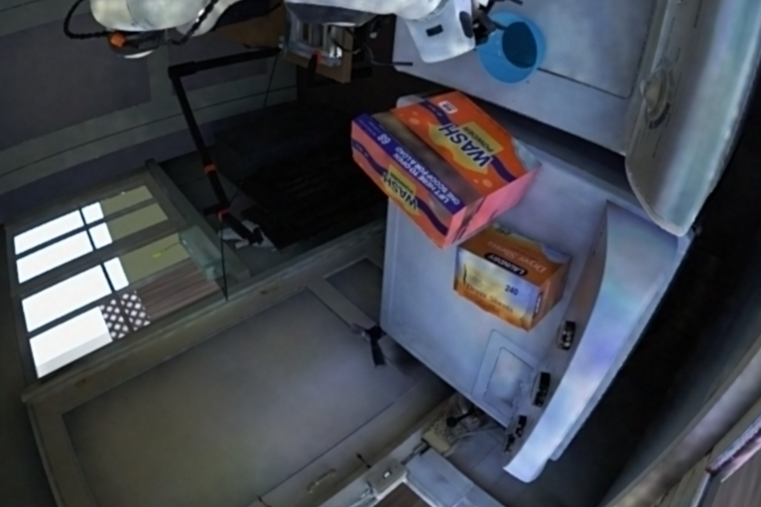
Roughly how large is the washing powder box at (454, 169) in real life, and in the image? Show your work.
Real size ≈ 25.1 cm
Opposite edges: (394, 108), (498, 214)
Apparent size = sqrt((498 - 394)^2 + (214 - 108)^2) = 148 px
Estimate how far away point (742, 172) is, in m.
1.256
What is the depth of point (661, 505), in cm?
56.4
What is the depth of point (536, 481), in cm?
112.5
